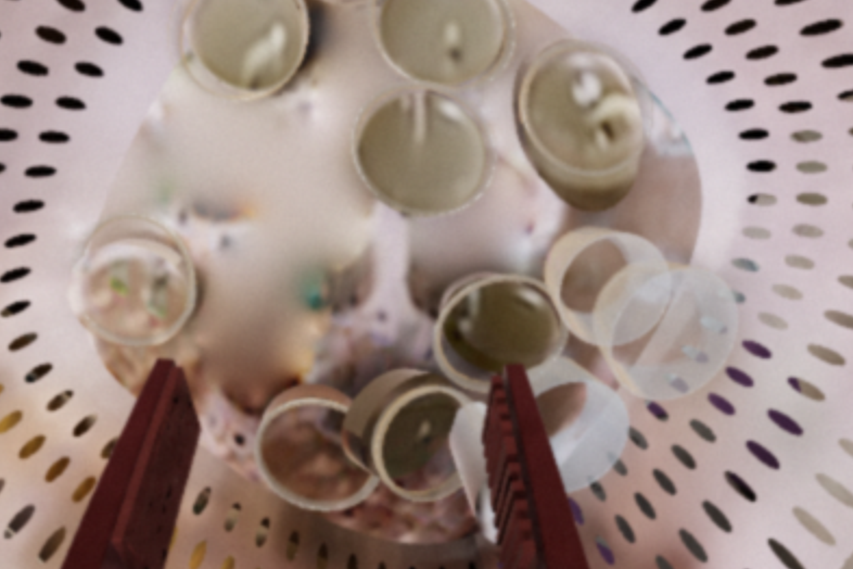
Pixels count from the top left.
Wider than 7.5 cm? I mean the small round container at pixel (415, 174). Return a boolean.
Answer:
False
